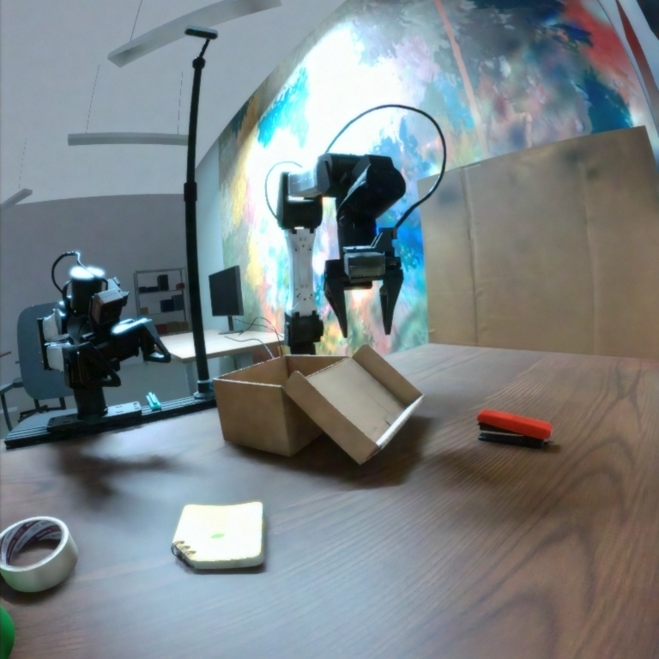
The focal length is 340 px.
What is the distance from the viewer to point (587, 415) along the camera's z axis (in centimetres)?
39.6

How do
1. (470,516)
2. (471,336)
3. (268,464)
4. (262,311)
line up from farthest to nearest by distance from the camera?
(262,311), (471,336), (268,464), (470,516)

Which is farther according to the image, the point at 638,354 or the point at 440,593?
the point at 638,354

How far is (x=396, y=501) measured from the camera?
0.984 feet

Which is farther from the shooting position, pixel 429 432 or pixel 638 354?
pixel 638 354

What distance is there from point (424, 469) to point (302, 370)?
322 millimetres

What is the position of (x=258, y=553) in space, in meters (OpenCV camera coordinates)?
(-0.056, 0.177, 0.221)

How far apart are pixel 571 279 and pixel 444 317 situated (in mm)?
470

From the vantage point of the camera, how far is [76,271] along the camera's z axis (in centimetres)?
43.6

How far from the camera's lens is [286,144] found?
183.0 centimetres

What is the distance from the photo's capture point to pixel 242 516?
27.3 cm

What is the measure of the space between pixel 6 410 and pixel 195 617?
1.939m

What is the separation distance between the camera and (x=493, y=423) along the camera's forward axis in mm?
384

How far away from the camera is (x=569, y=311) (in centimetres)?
76.2

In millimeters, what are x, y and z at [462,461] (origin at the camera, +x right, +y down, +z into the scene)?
(159, 157, 357)

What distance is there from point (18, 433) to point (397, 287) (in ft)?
2.386

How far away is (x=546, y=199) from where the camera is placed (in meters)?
0.771
